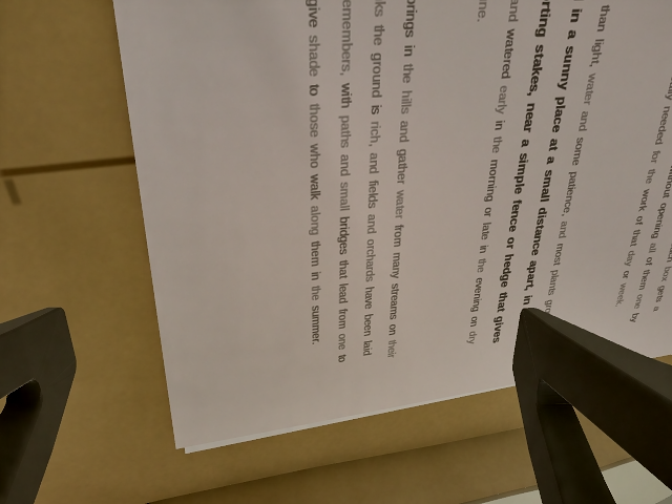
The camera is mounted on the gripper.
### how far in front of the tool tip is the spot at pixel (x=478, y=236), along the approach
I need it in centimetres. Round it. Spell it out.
eight centimetres

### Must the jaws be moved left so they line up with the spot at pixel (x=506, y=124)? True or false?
false

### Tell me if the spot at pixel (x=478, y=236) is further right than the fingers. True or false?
true

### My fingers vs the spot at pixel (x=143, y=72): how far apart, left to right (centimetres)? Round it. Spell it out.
four centimetres left

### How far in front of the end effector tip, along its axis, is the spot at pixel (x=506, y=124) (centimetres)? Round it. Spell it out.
eight centimetres

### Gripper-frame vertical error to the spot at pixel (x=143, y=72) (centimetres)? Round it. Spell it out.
four centimetres up

